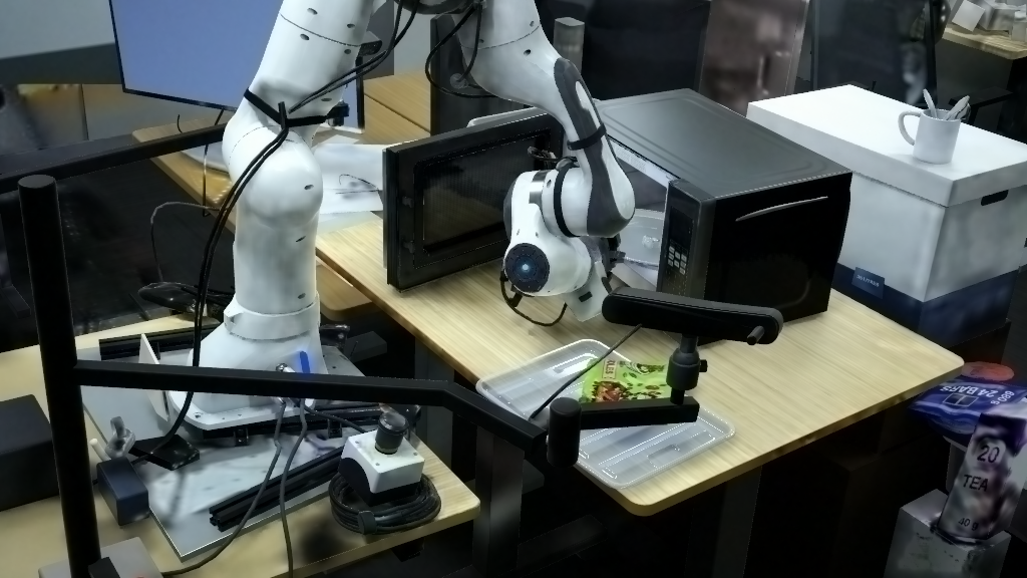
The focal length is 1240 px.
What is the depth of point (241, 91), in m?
2.68
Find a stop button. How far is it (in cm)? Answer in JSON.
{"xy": [399, 471], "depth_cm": 152.8}
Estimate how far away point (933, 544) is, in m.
2.24
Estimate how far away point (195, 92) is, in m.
2.73
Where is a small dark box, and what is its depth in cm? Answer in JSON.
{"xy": [116, 476], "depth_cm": 154.9}
